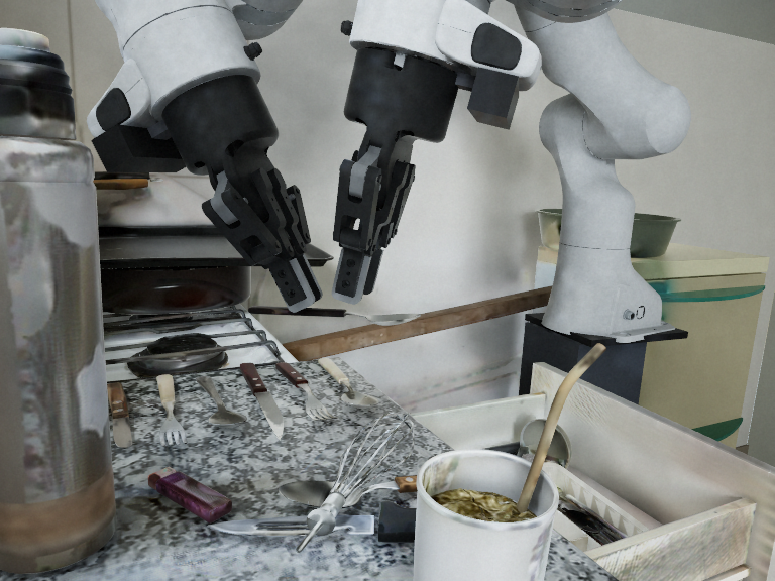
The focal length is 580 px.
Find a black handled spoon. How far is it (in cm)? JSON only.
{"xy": [311, 312], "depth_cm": 45.2}
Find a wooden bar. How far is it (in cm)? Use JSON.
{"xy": [385, 333], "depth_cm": 110.4}
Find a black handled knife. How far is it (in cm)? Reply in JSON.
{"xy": [243, 524], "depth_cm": 39.4}
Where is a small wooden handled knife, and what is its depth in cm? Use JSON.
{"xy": [119, 410], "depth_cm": 56.5}
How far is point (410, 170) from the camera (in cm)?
42.8
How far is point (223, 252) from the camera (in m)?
1.030
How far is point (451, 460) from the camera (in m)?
0.346
